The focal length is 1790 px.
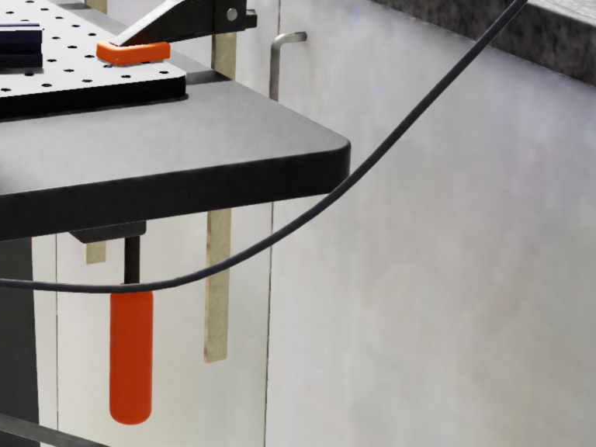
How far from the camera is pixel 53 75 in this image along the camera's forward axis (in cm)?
104.9

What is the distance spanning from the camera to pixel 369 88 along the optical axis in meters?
1.299

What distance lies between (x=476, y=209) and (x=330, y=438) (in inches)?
11.79

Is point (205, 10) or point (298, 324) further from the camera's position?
point (298, 324)

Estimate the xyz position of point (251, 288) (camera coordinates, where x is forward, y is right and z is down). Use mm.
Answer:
(1509, -40, 55)

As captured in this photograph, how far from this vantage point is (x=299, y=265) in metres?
1.428

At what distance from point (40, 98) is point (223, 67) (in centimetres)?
15.9

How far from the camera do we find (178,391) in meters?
1.669

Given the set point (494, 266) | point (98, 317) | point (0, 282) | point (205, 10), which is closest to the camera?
point (0, 282)

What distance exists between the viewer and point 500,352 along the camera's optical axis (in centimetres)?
119.8

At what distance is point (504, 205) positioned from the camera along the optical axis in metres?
1.172

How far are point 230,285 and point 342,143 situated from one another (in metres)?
0.571

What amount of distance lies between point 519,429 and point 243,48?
1.429 ft

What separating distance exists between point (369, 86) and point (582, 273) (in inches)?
10.34

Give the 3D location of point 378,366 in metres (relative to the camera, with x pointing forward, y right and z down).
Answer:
(1.341, 0.060, 0.107)

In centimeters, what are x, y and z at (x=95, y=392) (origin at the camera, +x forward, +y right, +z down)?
(185.4, -21.0, 17.5)

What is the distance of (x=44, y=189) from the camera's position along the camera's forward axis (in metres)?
0.892

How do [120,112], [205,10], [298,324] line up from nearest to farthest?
[120,112] < [205,10] < [298,324]

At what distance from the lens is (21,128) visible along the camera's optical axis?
989 millimetres

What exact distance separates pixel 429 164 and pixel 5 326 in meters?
0.312

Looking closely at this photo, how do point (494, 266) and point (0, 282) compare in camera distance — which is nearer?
point (0, 282)

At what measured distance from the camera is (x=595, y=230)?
1.091 metres

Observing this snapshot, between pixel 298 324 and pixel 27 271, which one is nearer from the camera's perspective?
pixel 27 271
